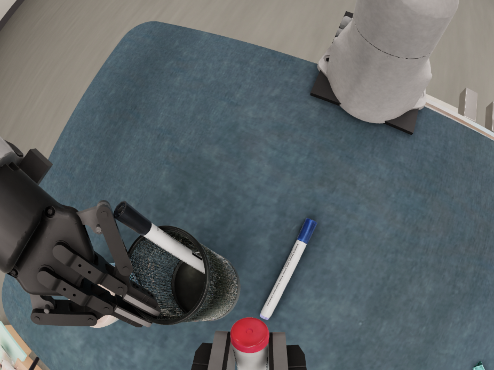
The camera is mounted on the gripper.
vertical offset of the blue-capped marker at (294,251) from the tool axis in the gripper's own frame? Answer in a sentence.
The up/down move of the end effector in its own frame that lines it up with the blue-capped marker at (294,251) is 11.4 cm down.

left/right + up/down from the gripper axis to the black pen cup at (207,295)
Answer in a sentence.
To center the black pen cup at (207,295) on the tool axis, the gripper moves 4.2 cm left and 6.5 cm down.

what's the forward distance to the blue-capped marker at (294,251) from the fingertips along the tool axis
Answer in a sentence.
The remaining forward travel before the fingers are even with the blue-capped marker at (294,251) is 23.2 cm.

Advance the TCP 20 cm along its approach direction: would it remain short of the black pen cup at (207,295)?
No

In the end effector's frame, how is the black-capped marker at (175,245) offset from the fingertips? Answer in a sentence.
The hand-frame displacement from the fingertips to the black-capped marker at (175,245) is 7.7 cm left, 4.3 cm down and 13.9 cm forward.

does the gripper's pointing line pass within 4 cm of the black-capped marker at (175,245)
No

